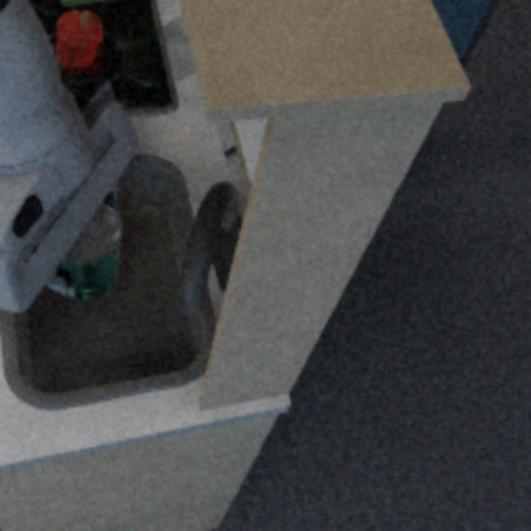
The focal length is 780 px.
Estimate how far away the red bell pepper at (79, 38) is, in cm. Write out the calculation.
Real size ~ 5.6 cm
Opposite edges: (79, 13), (79, 67)
Size in pixels = 67 - 13 = 54 px
Depth = focal length * real size / size in pixels = 780 * 5.6 / 54 = 80.9 cm
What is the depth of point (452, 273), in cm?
155.5
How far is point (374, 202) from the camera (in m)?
0.421
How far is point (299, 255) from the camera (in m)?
0.453
